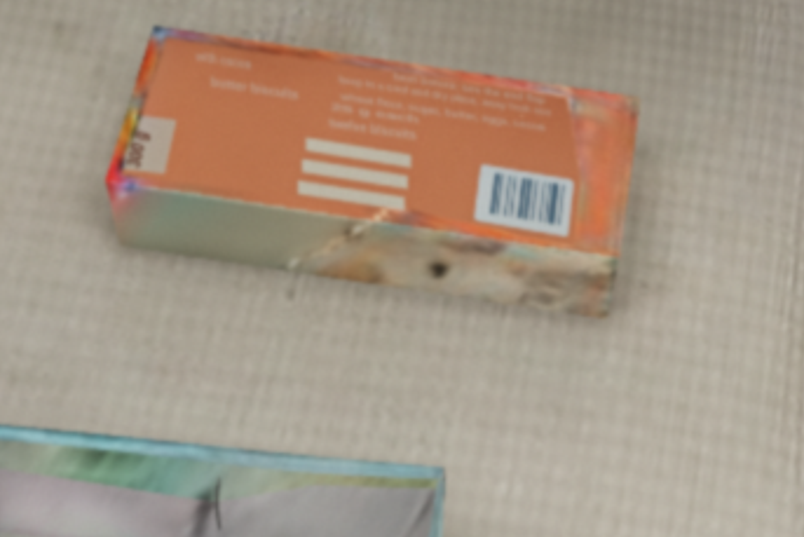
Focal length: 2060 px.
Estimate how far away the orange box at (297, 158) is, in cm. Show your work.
True size ≈ 22.0 cm
Opposite edges: (119, 132), (625, 208)
Size in the image = √((625 - 119)² + (208 - 132)²) = 512 px
Depth = focal length × true size / size in the image = 2060 × 22.0 / 512 = 88.5 cm
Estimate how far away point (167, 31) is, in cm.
91.4
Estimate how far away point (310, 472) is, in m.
0.762
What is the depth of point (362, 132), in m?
0.896
